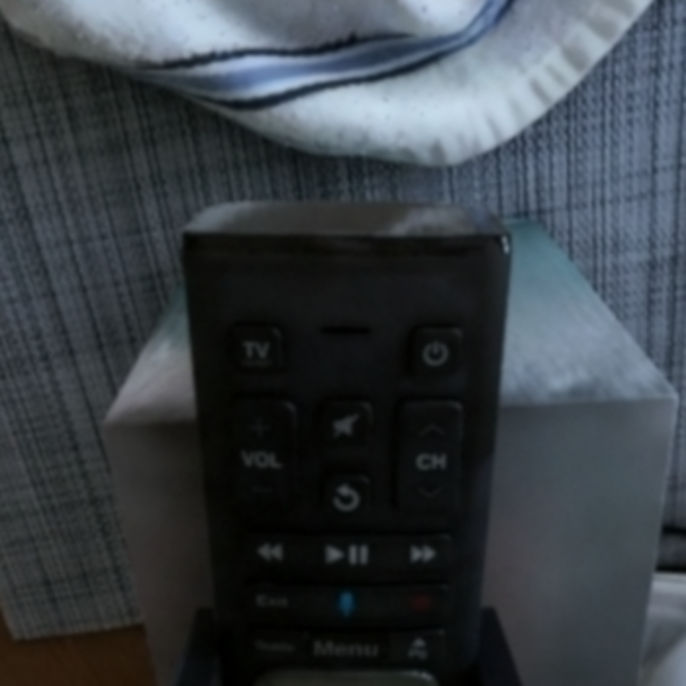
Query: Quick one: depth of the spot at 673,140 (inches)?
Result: About 10.0 in.
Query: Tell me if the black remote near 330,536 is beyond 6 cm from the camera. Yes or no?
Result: Yes.
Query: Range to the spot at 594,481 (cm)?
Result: About 15.6 cm.
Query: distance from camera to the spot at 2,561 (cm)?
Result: About 32.2 cm.
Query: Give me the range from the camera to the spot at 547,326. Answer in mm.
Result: About 181 mm.
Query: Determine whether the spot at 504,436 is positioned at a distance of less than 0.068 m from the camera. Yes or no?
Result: No.
